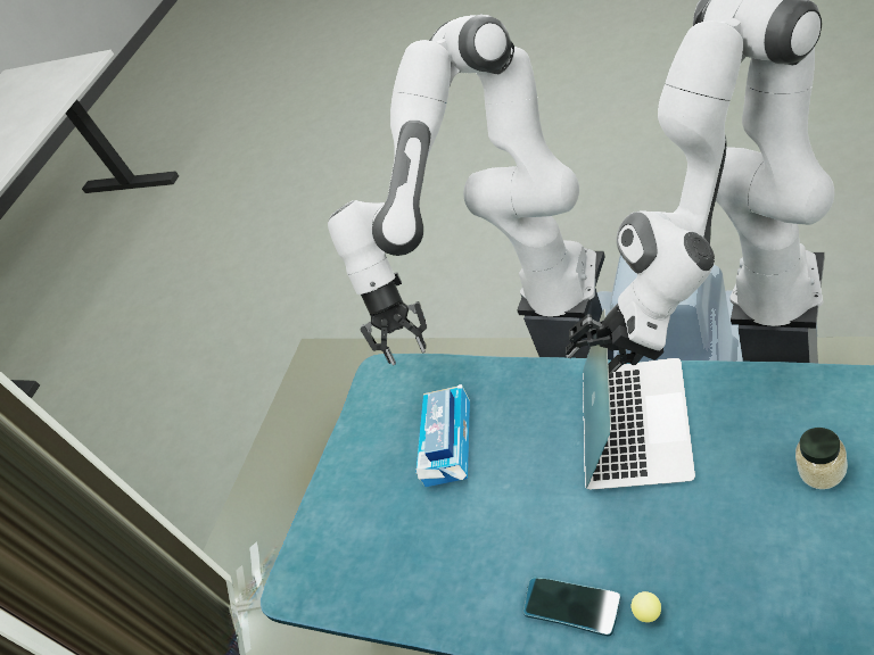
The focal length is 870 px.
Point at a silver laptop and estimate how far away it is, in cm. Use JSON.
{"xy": [623, 408], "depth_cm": 183.4}
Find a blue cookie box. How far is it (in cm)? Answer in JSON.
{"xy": [427, 472], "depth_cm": 183.4}
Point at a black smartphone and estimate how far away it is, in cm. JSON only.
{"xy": [557, 598], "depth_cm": 161.0}
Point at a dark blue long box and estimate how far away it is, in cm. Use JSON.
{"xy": [438, 439], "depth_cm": 184.0}
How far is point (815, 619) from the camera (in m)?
1.444
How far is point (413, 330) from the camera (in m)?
1.820
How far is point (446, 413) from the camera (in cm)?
187.9
